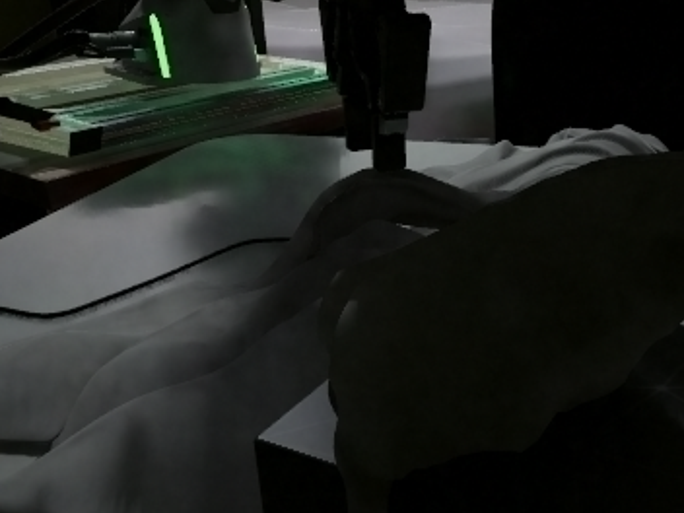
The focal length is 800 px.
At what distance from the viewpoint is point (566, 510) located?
0.540ft

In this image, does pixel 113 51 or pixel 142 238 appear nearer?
pixel 142 238

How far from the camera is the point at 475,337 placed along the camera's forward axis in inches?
5.50

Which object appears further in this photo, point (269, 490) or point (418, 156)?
point (418, 156)

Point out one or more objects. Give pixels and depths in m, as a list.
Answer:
- tissue (467,329): 0.139 m

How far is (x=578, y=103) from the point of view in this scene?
4.210ft

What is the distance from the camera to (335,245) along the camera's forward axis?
0.553 meters

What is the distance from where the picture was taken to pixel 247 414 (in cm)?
31.0

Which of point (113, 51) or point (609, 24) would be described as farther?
point (609, 24)

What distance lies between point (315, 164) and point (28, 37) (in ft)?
1.637

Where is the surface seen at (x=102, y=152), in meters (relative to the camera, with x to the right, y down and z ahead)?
(-0.273, -0.118, 0.969)

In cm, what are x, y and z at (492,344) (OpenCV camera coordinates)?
(2.7, 1.6, 14.1)

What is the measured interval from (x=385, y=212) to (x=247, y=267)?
11.6cm

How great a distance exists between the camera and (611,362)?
15.2 cm

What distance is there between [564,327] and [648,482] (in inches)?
2.16

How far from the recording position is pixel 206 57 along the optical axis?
105.5 centimetres

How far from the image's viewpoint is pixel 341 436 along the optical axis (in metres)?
0.160
